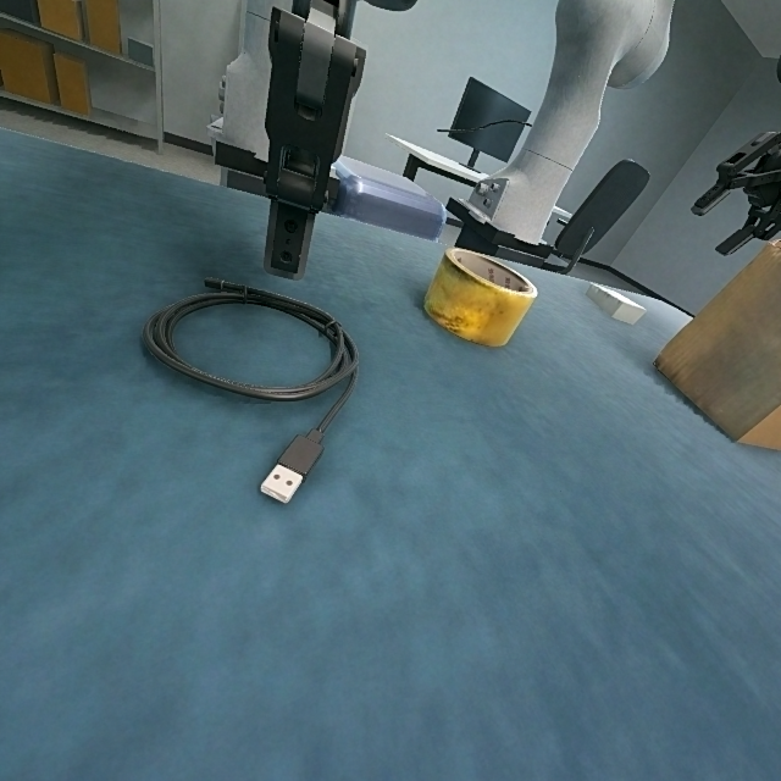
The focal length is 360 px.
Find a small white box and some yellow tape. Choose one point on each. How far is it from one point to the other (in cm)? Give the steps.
Small white box: at (613, 309), depth ~ 57.8 cm
Yellow tape: at (489, 291), depth ~ 29.3 cm
Difference across the image ~ 28.1 cm
Depth difference = 57.8 - 29.3 = 28.5 cm
Distance = sqrt(difference across the image**2 + depth difference**2) = sqrt(28.1**2 + 28.5**2) = 40.0 cm
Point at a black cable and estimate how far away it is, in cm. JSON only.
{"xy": [295, 461], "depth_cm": 15.0}
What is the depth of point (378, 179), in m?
0.64
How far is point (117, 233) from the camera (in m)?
0.26
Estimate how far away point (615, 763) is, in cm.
11.4
